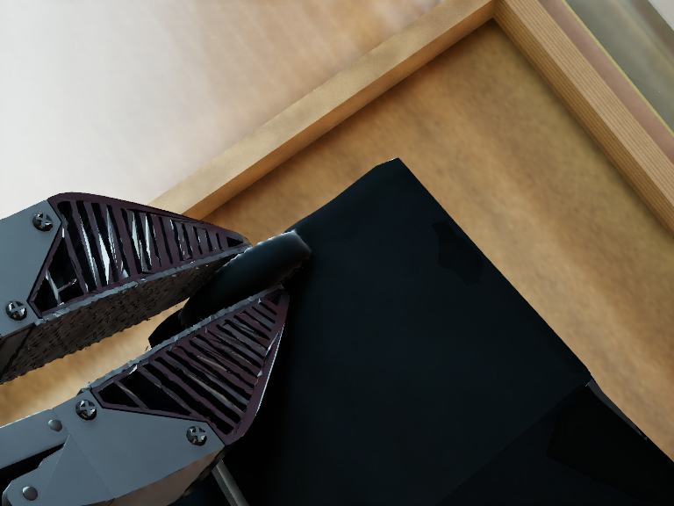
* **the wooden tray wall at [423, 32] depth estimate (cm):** 54.5
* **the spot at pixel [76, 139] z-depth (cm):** 55.8
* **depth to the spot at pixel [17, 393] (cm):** 52.8
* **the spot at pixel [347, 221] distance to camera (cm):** 44.5
